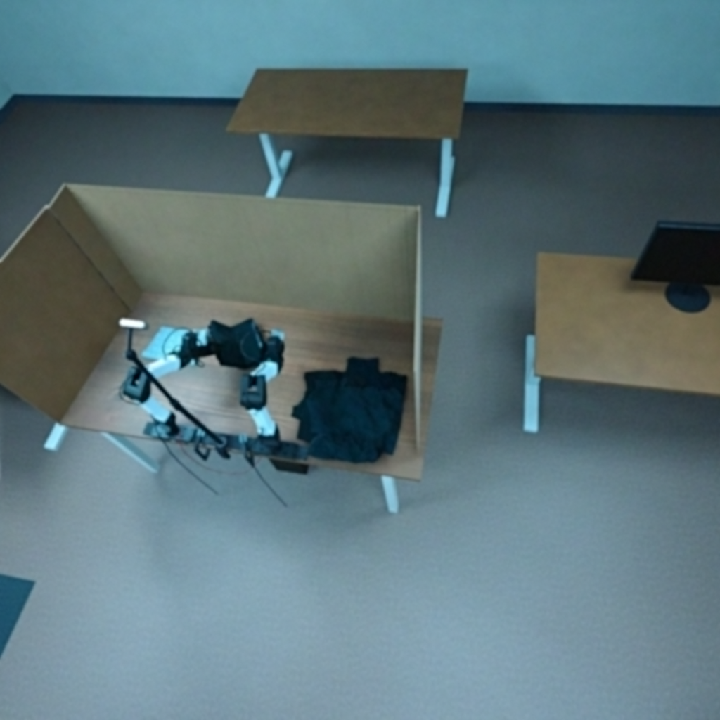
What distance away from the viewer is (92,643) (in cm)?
269.3

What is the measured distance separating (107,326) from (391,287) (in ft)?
4.889

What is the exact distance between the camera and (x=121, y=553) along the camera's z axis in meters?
2.920

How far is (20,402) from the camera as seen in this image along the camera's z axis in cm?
352.3

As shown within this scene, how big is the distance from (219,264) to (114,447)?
58.86 inches

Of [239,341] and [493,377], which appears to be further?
[493,377]

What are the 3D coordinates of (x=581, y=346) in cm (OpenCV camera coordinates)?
(103.6, -6.1, 244.8)

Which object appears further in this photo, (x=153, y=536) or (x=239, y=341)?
(x=153, y=536)

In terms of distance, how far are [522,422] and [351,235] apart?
159.0cm

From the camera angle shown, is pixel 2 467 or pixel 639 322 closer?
pixel 639 322

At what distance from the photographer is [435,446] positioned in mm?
3050

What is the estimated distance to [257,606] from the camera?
8.862 feet

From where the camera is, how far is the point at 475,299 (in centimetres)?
356.6

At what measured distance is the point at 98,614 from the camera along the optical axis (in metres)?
2.763

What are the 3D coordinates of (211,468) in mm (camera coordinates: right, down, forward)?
(-890, 650, 3127)

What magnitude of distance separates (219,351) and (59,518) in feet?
5.127

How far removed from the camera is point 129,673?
2602 mm
